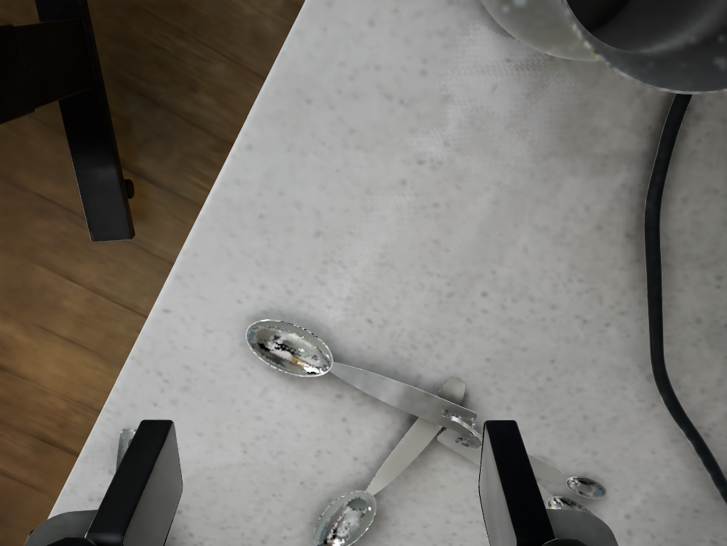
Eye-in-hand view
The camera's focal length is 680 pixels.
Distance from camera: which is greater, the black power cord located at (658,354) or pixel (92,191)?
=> Pixel (92,191).
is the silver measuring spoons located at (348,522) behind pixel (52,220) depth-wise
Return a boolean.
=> False
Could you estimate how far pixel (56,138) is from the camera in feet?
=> 4.1 feet.
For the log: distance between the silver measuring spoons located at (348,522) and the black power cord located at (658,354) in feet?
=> 0.7 feet.
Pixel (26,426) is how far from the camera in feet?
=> 5.0 feet.
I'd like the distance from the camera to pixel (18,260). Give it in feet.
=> 4.5 feet.
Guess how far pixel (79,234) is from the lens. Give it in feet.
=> 4.4 feet.
